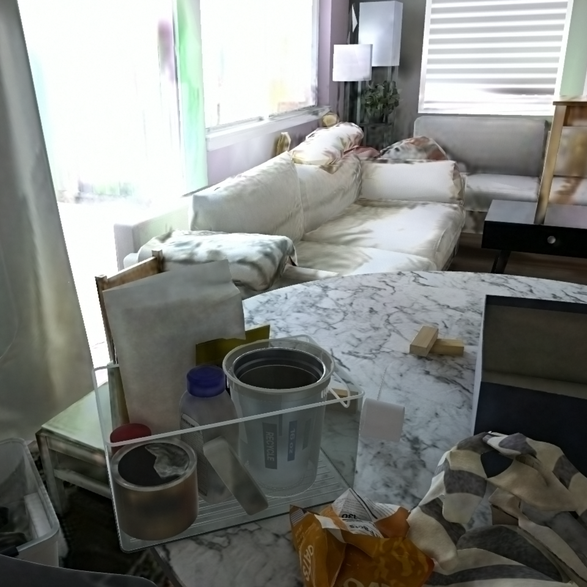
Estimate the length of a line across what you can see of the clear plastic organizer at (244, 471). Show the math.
Real size ≈ 24.7 cm
Opposite edges: (106, 461), (360, 421)
Size in pixels = √((360 - 106)² + (461 - 421)²) = 257 px
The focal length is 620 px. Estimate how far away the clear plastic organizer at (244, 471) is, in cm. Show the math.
Distance = focal length · real size / size in pixels = 620 · 24.7 / 257 = 59.6 cm
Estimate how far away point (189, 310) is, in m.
0.630
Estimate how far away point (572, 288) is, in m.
1.212
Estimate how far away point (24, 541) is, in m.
1.486
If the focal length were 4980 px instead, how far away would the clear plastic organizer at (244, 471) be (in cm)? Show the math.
Distance = focal length · real size / size in pixels = 4980 · 24.7 / 257 = 478.6 cm
